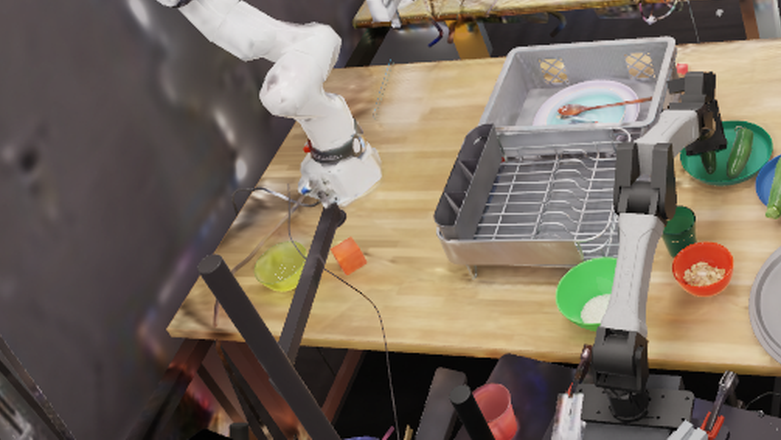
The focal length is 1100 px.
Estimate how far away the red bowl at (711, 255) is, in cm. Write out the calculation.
Physical span: about 10.7 cm
Edge pixels: (672, 269), (732, 269)
Span in the image = 732 - 672 = 60 px
Depth = focal length * physical span / span in the image = 1100 * 10.7 / 60 = 196.2 cm
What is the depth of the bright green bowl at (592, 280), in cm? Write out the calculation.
Physical span: about 9.4 cm
Edge pixels: (560, 280), (605, 295)
Span in the image = sqrt((605 - 560)^2 + (295 - 280)^2) = 47 px
Depth = focal length * physical span / span in the image = 1100 * 9.4 / 47 = 220.0 cm
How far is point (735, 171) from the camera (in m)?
2.17
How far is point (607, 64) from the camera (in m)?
2.52
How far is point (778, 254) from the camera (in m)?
2.00
